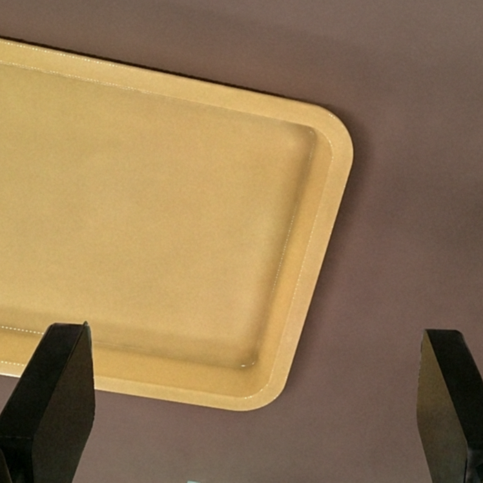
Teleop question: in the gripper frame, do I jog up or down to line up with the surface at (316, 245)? It's down in the gripper's frame.
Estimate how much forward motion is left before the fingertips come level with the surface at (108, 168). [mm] About 375mm, forward only.
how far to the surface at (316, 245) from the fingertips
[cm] About 37.8cm straight-line.
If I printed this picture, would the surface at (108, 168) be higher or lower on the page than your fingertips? The surface at (108, 168) is higher in the picture.
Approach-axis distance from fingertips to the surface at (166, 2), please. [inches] I'd say 14.3in.
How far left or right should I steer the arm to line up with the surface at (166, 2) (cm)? Best guess: 6.7cm left.
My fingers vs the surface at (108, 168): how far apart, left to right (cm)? Probably 11.6cm left.
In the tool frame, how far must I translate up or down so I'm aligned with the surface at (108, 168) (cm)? It's 7.3cm down.
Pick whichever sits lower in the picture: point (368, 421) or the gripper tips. In the picture, point (368, 421) appears lower than the gripper tips.
